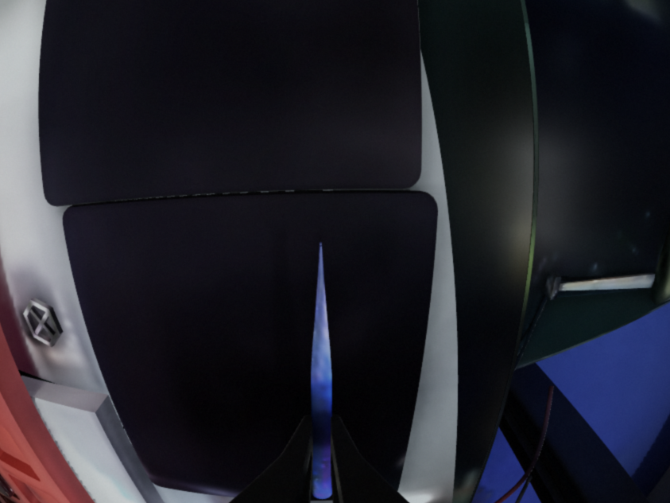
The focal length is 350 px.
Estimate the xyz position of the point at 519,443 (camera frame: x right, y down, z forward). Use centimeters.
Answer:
(35.4, 36.6, 52.8)

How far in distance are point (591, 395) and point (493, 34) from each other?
5.498 ft

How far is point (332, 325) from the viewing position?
13.2 cm

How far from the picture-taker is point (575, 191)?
9.61 inches

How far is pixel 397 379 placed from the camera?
14.2 centimetres

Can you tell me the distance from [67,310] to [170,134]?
10.5 cm

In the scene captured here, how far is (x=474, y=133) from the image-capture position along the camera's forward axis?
0.120 metres

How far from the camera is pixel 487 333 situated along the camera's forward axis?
0.146m

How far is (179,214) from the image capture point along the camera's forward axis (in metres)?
0.117

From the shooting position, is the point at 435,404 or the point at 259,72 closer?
the point at 259,72

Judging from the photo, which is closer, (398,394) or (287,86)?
(287,86)

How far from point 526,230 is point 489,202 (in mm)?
23

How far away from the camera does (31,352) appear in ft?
0.459

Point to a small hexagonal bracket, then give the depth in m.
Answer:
[44, 318], 0.131 m

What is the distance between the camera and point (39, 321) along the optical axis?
0.131 m

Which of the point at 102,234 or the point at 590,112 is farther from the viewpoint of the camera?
the point at 590,112

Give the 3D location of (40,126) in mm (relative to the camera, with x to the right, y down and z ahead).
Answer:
(-123, -53, 102)

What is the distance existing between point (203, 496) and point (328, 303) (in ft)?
0.553
